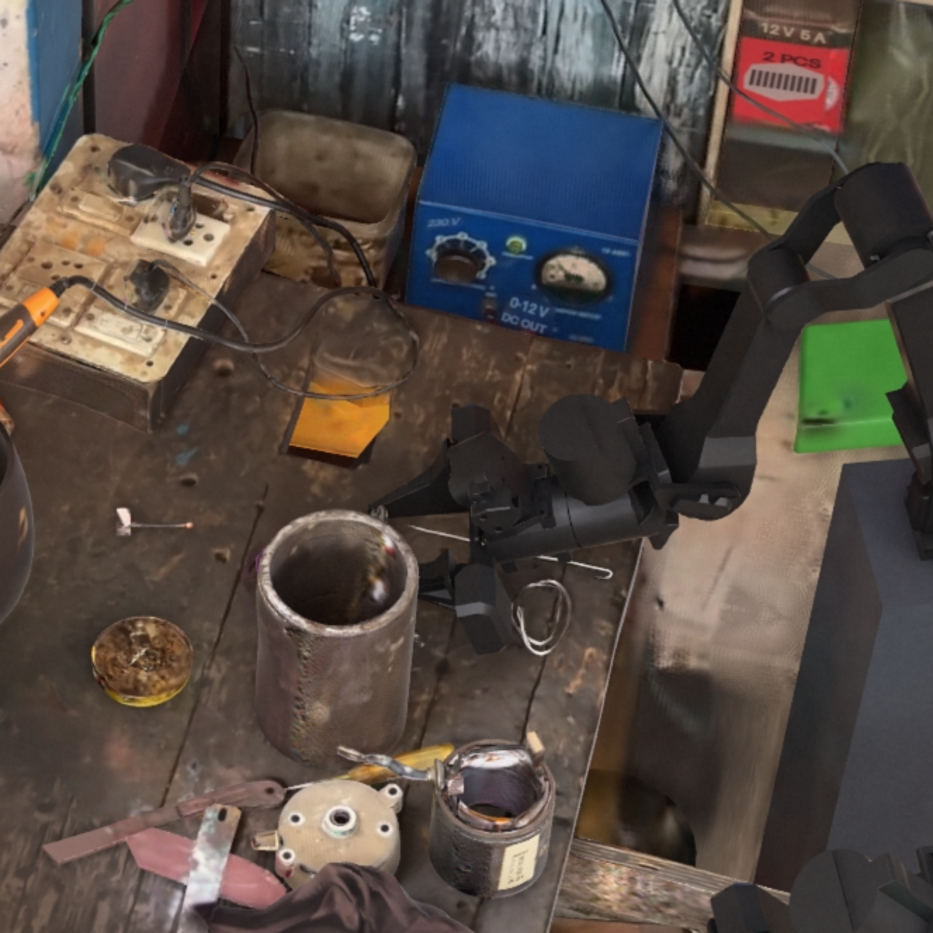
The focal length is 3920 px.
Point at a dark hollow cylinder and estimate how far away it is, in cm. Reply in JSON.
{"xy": [337, 642], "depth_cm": 267.5}
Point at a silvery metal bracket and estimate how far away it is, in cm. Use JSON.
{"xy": [215, 845], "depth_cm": 273.2}
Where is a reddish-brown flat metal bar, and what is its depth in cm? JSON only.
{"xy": [66, 853], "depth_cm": 272.9}
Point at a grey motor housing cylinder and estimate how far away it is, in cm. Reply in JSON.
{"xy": [491, 857], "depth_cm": 268.6}
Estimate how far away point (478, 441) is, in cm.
277.6
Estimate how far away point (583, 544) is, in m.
2.811
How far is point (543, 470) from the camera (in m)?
2.812
